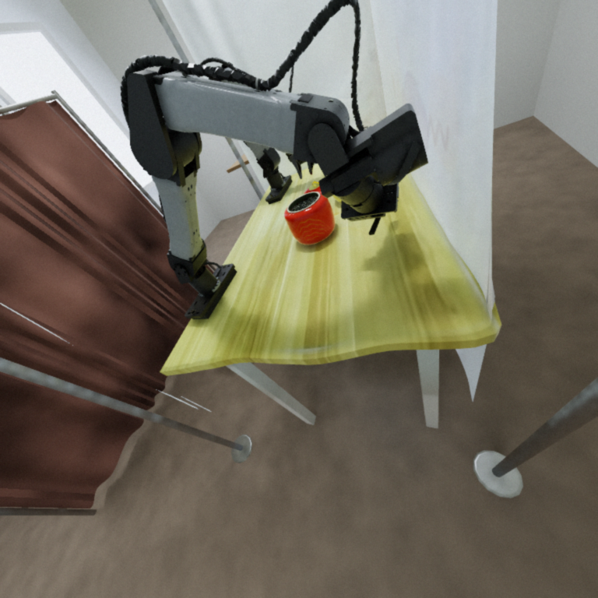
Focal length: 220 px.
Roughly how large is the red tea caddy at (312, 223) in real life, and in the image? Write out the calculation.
True span ~ 14.3 cm
Opposite edges: (300, 195), (320, 241)
Apparent span = sqrt((320 - 300)**2 + (241 - 195)**2) = 50 px
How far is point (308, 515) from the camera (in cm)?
82.1
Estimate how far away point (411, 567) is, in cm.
65.2
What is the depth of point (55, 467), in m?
1.06
